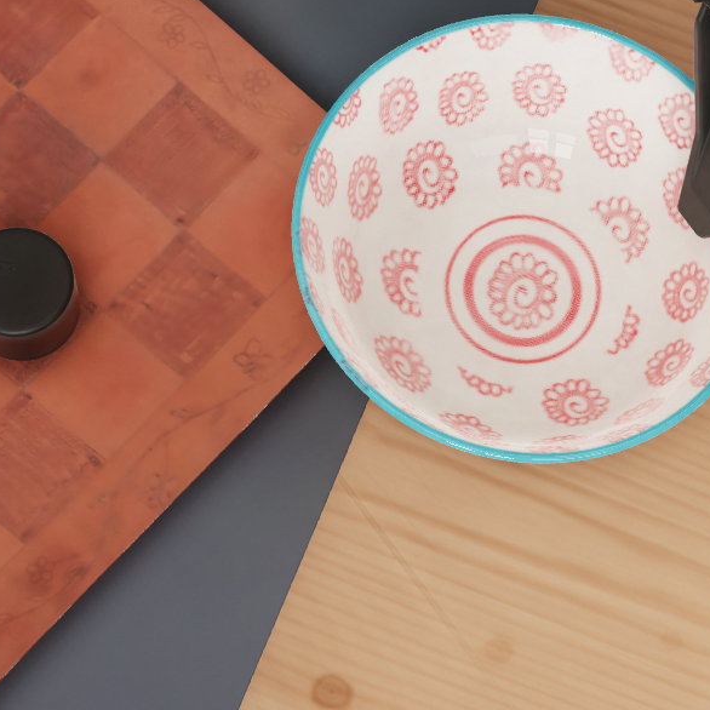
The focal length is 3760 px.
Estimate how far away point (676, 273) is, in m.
0.972
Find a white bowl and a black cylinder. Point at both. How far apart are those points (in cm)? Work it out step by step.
White bowl: pixel (534, 227), depth ≈ 98.3 cm
Black cylinder: pixel (19, 293), depth ≈ 95.0 cm
Gap in the image plane ≈ 13.0 cm
Depth gap = 98.3 - 95.0 = 3.3 cm
Total distance = √(gap in the image plane² + depth gap²) = √(13.0² + 3.3²) = 13.4 cm
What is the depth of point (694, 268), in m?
0.967
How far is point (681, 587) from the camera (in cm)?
96.7
